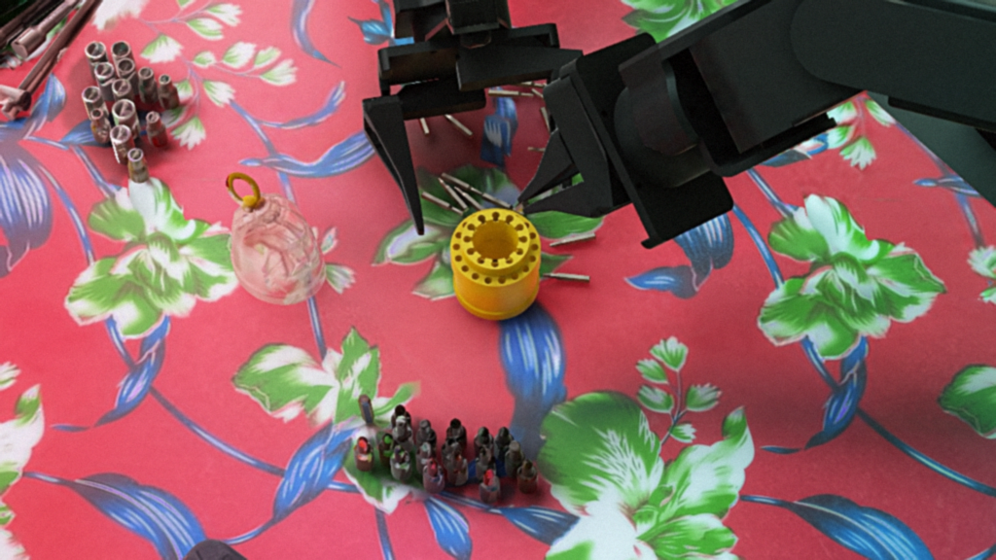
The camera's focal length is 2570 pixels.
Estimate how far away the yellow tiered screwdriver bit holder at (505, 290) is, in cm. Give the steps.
Physical span ≈ 6.5 cm
Edges: (495, 208), (495, 319)
Span in the image = 319 - 208 = 111 px
Distance from the camera = focal length · physical span / span in the image = 2570 · 6.5 / 111 = 150.5 cm
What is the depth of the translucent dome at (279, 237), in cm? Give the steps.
Physical span ≈ 4.6 cm
Edges: (232, 240), (314, 235)
Span in the image = √((314 - 232)² + (240 - 235)²) = 82 px
Distance from the camera = focal length · physical span / span in the image = 2570 · 4.6 / 82 = 144.2 cm
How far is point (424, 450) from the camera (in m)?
1.387
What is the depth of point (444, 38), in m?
1.436
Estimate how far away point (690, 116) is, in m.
1.245
